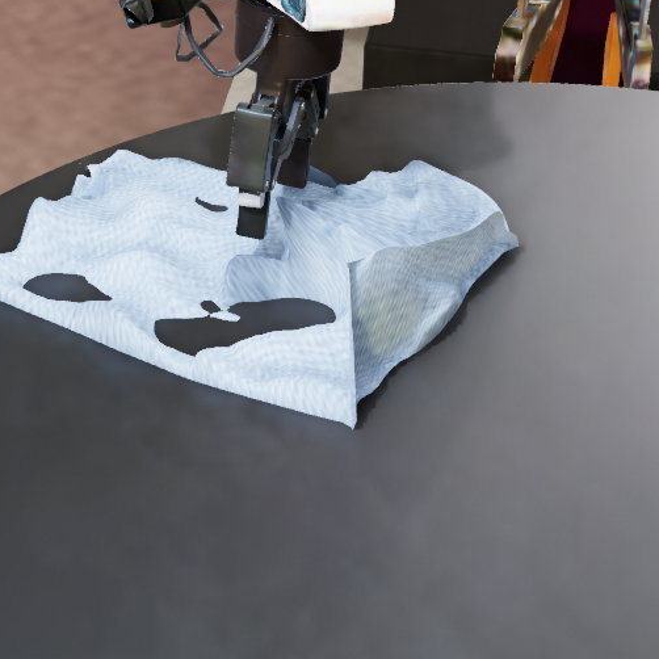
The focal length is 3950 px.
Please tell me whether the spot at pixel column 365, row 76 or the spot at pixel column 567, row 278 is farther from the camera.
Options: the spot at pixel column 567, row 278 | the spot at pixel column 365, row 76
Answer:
the spot at pixel column 365, row 76
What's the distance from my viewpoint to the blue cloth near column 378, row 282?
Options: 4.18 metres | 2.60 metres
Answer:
2.60 metres
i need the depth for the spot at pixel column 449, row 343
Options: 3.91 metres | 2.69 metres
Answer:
2.69 metres
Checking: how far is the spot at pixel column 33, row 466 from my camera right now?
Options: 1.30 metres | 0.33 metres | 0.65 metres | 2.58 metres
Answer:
2.58 metres
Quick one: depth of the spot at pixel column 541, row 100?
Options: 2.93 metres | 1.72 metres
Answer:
2.93 metres
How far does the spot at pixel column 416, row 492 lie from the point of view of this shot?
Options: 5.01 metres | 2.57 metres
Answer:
2.57 metres
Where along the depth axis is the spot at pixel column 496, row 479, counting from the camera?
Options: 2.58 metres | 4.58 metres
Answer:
2.58 metres
